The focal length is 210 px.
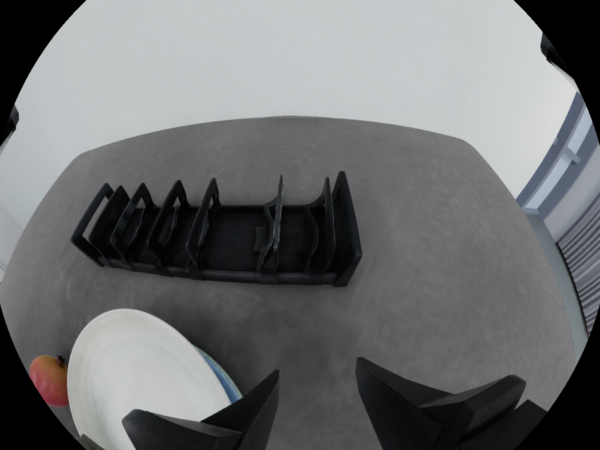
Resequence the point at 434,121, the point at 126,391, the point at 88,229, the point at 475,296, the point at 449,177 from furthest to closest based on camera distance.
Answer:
the point at 434,121 → the point at 449,177 → the point at 88,229 → the point at 475,296 → the point at 126,391

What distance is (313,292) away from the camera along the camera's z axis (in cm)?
24.4

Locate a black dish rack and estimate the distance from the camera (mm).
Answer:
(276, 246), 192 mm

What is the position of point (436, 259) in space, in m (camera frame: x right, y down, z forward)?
(0.203, 0.051, 0.270)

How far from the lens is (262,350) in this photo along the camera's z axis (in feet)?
0.656

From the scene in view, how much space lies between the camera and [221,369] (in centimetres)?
16.1

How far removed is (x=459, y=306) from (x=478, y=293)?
0.161ft

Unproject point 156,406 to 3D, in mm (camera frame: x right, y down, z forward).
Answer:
(-124, 156, 107)

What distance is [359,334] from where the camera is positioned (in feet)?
0.693

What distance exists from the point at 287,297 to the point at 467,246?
305 mm

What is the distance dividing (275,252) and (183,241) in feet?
0.540

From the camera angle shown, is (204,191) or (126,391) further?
(204,191)

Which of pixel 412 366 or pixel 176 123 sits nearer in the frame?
pixel 412 366

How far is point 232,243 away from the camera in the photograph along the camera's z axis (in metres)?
0.273

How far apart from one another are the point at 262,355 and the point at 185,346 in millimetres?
89

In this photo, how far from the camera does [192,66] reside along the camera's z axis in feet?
1.299

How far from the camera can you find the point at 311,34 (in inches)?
14.06

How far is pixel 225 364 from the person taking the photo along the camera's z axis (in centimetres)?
18.6
